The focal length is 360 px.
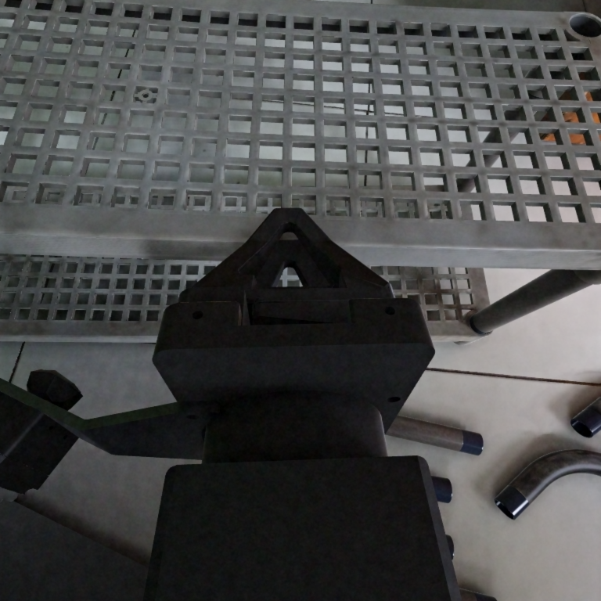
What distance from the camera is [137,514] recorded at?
0.370m

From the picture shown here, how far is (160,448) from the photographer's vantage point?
0.119m

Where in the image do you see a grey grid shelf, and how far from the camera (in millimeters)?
(47, 328), 389 millimeters

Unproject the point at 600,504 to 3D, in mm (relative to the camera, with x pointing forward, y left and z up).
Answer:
(389, -328, -223)

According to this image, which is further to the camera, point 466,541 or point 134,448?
point 466,541

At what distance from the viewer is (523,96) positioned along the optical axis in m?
0.240

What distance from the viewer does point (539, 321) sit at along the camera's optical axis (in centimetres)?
45.7

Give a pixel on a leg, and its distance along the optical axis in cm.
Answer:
(543, 291), 28.9 cm

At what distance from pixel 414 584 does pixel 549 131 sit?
276 mm

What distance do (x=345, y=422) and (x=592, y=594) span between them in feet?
1.551

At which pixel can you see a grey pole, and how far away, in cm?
(411,433), 38.4 cm

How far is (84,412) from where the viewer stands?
40.2 centimetres

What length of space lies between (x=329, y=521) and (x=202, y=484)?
2.6cm

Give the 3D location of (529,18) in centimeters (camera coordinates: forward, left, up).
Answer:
(26.6, -17.1, 21.1)

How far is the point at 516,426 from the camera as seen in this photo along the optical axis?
413 millimetres

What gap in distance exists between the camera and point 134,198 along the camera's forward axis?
496 millimetres

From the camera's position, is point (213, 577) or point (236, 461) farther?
point (236, 461)

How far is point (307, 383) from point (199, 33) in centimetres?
26.5

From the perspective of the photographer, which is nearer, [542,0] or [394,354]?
[394,354]

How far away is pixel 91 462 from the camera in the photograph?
38.5 cm
